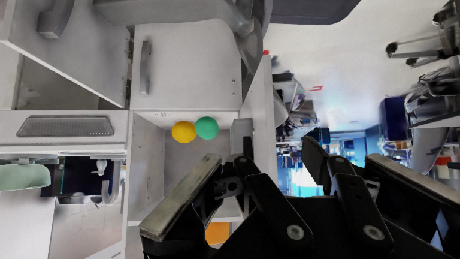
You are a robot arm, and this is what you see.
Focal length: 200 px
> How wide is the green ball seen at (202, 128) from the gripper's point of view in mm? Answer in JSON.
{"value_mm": 59}
